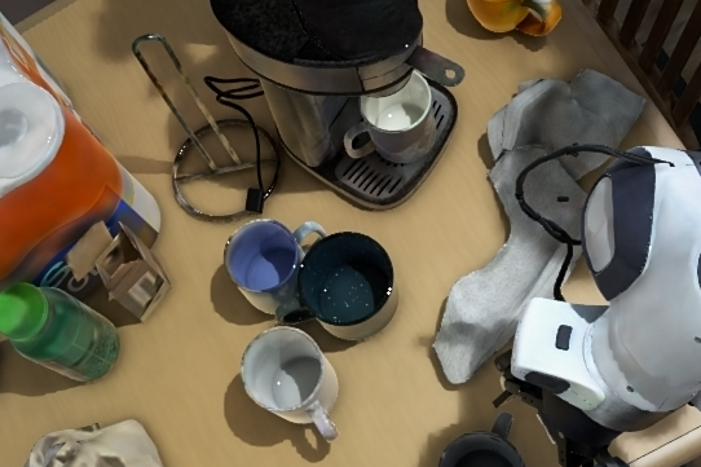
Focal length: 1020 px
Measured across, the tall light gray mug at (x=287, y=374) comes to 0.09 m.
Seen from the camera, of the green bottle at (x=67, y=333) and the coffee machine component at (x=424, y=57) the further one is the green bottle.
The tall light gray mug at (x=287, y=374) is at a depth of 1.19 m.
